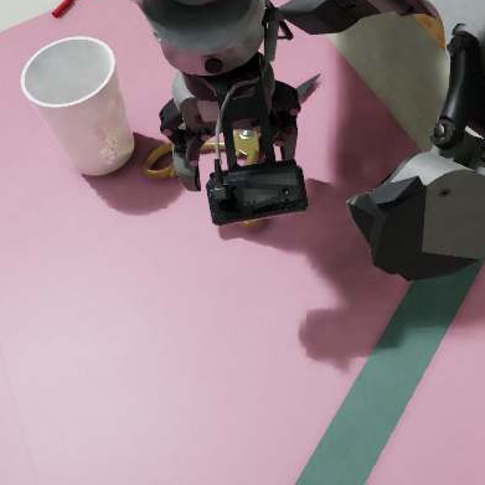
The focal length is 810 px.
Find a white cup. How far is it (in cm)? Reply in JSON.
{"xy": [52, 81], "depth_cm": 74.1}
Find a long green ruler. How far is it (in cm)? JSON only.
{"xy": [387, 397], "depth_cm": 59.4}
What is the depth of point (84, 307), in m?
0.685
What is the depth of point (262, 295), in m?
0.664
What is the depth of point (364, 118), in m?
0.757
